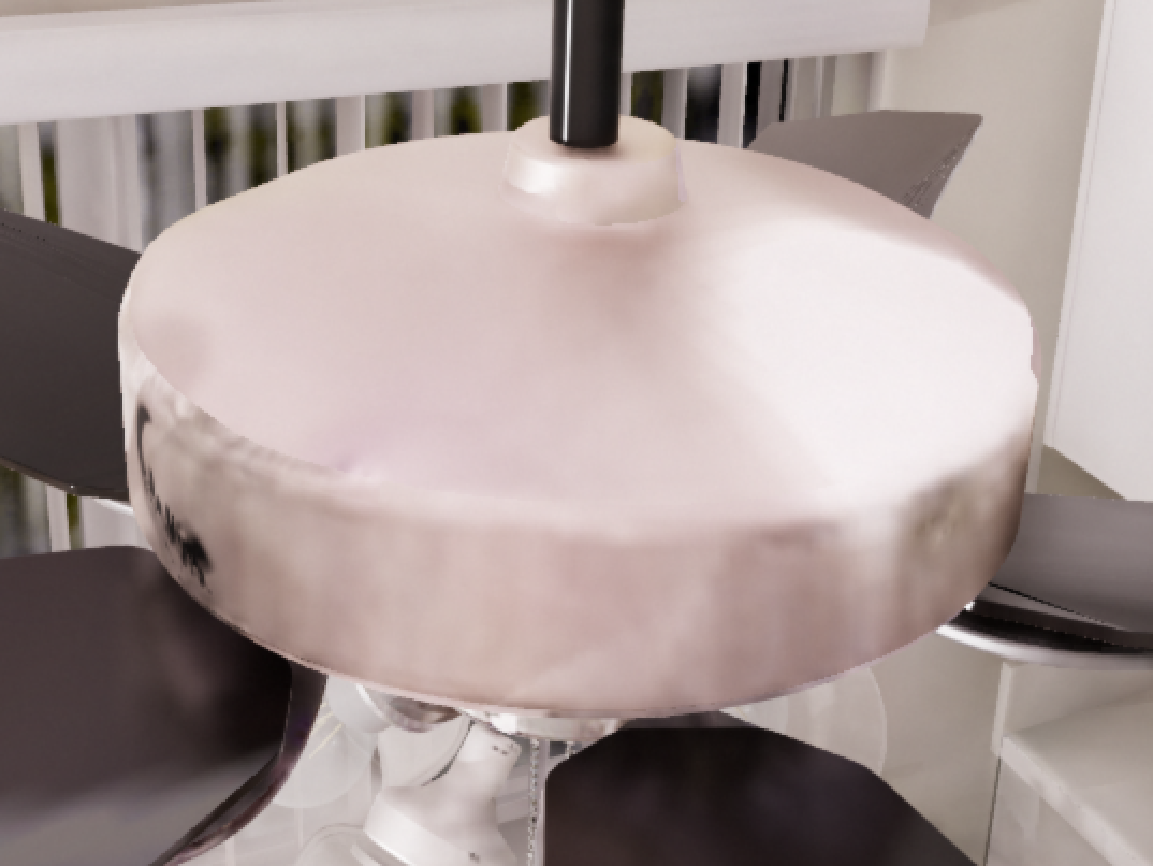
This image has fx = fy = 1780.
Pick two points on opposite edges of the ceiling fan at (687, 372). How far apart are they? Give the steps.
Real span ≈ 26.7 cm
Endpoints: (120, 372), (1040, 372)
Span in pixels = 1040 − 120 = 920 px
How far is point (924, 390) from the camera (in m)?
0.500
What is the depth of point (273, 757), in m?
0.494
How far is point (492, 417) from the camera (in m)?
0.459
